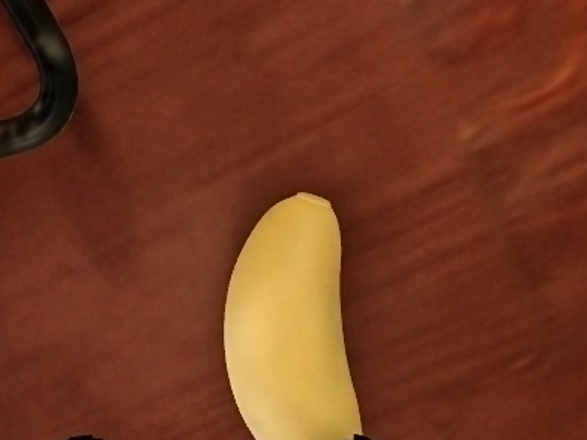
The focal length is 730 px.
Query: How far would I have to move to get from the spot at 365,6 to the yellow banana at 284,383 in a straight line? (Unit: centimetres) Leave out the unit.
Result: 10.0
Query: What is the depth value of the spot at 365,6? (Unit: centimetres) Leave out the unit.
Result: 19.2
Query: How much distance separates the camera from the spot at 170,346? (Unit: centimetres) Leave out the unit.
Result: 22.3
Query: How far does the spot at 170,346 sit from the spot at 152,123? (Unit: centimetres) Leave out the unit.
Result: 6.9
